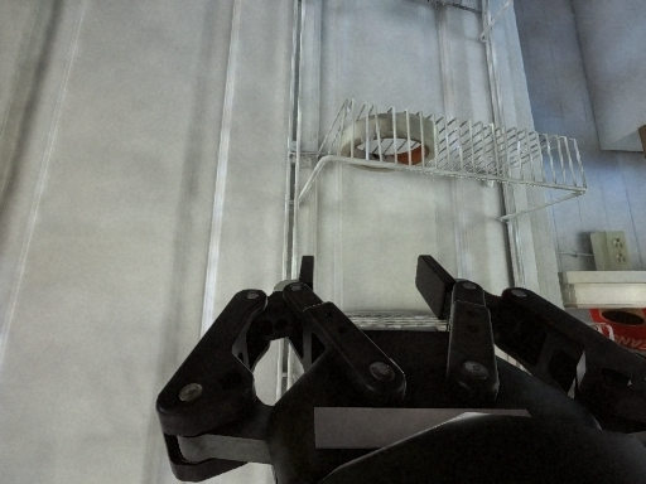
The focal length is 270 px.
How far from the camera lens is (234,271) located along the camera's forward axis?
0.30 metres

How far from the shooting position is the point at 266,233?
320 millimetres

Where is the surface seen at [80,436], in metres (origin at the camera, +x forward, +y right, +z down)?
(0.251, -0.223, 0.179)

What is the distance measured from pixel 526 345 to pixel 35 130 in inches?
18.50

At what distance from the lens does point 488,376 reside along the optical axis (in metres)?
0.07

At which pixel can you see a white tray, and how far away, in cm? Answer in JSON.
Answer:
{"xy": [575, 293], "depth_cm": 43.8}

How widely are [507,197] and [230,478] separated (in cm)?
48.2

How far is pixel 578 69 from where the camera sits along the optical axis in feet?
2.94

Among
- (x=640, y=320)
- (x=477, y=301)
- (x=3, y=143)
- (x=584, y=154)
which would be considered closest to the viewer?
(x=477, y=301)

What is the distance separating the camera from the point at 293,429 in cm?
6.4

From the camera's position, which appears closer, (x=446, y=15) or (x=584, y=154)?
(x=446, y=15)

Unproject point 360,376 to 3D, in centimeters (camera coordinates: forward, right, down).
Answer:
(7.2, 1.0, 3.5)

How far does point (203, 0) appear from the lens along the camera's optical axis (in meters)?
0.36

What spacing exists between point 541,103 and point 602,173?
0.28m

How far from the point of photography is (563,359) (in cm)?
10.1

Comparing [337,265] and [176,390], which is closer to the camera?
[176,390]

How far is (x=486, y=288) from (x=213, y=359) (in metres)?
0.38

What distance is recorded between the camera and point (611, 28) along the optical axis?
2.703 ft
